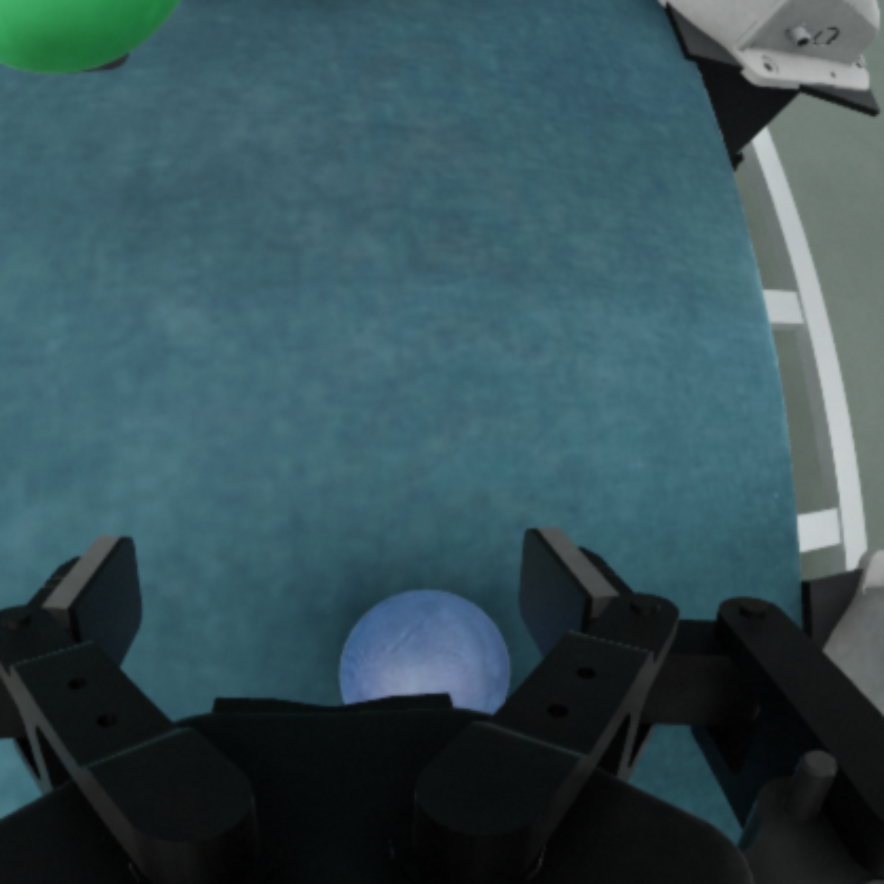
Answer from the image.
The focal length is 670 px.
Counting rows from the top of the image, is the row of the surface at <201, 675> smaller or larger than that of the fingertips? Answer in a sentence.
The row number is larger for the surface at <201, 675>.

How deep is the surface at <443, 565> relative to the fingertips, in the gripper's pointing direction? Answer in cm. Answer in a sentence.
The approach depth from the fingertips to the surface at <443, 565> is about 12 centimetres.

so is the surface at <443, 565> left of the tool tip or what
No.

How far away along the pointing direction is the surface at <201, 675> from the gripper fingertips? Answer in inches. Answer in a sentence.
The forward distance from the fingertips along the gripper's axis to the surface at <201, 675> is 4 inches.

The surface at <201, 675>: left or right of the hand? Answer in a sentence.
Relative to the end effector, the surface at <201, 675> falls on the left.

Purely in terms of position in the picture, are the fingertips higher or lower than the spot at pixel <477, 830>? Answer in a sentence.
The fingertips are higher in the picture.

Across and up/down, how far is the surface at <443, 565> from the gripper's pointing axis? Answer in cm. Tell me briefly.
Move the gripper 5 centimetres right and 5 centimetres down.

